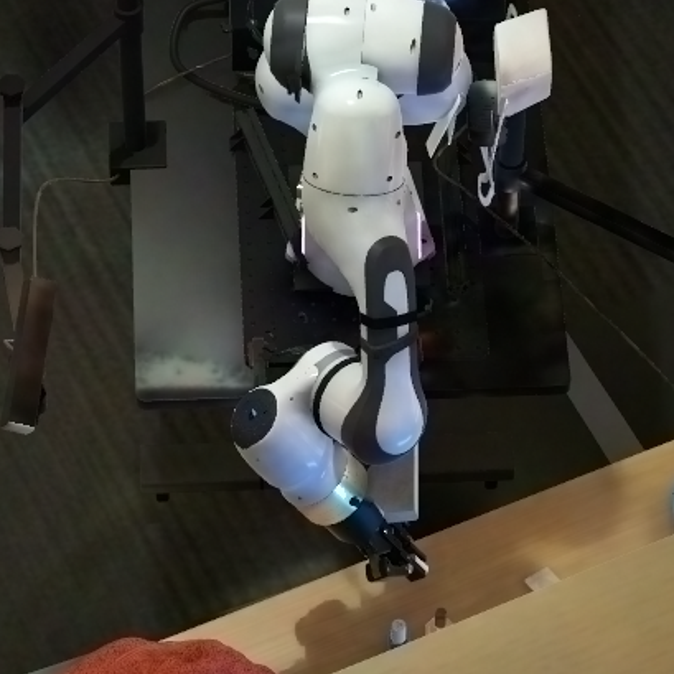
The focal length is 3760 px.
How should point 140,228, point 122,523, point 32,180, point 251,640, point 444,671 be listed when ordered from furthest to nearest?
point 32,180 > point 122,523 > point 140,228 > point 251,640 > point 444,671

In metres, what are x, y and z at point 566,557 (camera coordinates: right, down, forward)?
(0.277, 0.267, 4.538)

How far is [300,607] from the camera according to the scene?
4493 millimetres

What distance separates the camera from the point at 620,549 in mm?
4546

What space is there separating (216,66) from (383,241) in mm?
917

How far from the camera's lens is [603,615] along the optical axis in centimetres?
357.0

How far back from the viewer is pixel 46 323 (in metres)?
4.152

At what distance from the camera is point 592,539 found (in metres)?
4.555

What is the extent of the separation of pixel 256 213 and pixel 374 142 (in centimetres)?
73.6

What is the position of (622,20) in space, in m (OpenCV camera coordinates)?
(0.461, -0.511, 6.076)

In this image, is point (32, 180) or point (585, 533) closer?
point (585, 533)

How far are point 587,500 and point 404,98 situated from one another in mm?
560

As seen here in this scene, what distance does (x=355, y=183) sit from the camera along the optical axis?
408.5 cm

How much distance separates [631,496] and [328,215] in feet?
2.278

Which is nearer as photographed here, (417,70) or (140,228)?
(417,70)

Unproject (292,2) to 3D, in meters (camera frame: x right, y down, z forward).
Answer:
(-0.049, -0.368, 4.134)

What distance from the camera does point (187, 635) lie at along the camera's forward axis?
175.88 inches

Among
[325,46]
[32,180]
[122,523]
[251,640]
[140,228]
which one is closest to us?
[325,46]

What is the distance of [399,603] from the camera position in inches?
177.01

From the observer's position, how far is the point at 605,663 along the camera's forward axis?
139.28 inches

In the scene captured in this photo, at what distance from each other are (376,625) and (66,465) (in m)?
1.156

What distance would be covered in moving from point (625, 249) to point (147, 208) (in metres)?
1.194

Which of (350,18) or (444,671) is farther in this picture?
(350,18)
